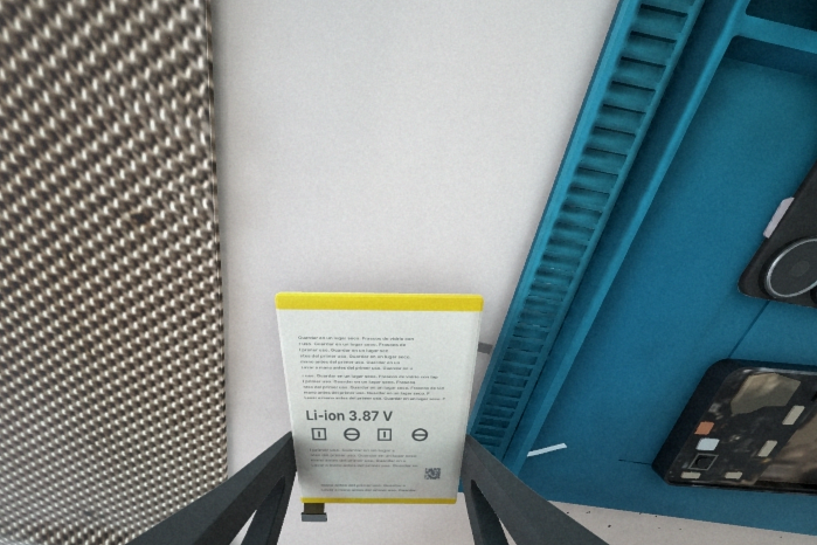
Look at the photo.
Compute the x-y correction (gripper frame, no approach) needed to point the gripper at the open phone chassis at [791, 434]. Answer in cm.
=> Right by 20.7 cm, down by 1.7 cm
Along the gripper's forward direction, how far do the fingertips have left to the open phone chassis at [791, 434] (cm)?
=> 2.3 cm
